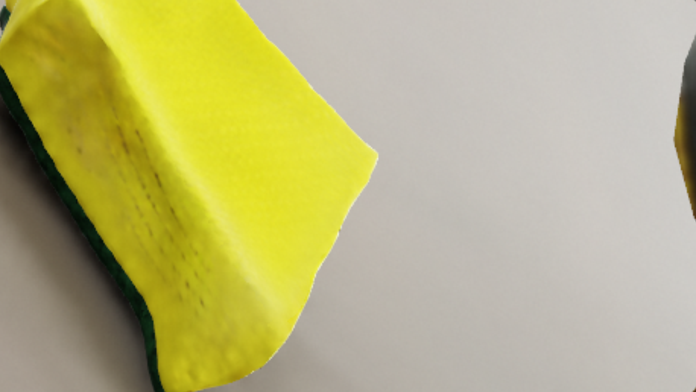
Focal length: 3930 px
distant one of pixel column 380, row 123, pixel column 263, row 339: pixel column 380, row 123
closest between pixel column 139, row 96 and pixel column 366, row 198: pixel column 139, row 96
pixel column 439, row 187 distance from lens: 725 mm
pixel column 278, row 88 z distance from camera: 613 mm
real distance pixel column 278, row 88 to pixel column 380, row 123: 112 mm
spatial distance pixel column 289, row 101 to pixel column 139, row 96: 30 mm
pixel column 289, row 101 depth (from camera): 614 mm
